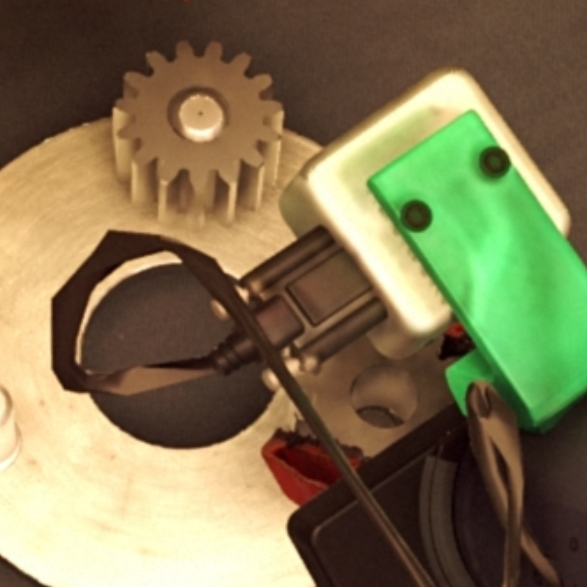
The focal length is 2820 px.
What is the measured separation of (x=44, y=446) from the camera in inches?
27.08

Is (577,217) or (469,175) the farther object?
(577,217)

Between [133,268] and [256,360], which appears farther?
[133,268]

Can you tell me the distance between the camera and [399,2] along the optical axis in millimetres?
754

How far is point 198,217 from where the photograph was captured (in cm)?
70.4

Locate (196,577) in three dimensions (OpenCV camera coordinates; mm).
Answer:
(-23, 68, 677)

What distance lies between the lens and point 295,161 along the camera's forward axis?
28.49 inches

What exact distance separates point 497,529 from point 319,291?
59 mm

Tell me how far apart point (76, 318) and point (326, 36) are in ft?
0.802

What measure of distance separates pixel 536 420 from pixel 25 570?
0.588 ft

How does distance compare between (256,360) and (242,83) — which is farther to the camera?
(242,83)

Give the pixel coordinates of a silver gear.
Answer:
(145,115)

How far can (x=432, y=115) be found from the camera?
0.553 metres

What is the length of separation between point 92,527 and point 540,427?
168 millimetres

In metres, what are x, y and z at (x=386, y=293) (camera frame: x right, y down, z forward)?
(0.018, 0.000, 0.545)

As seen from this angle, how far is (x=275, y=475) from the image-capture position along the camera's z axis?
25.32 inches

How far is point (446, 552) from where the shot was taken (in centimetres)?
56.8

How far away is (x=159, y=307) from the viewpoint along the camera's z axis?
2.341ft
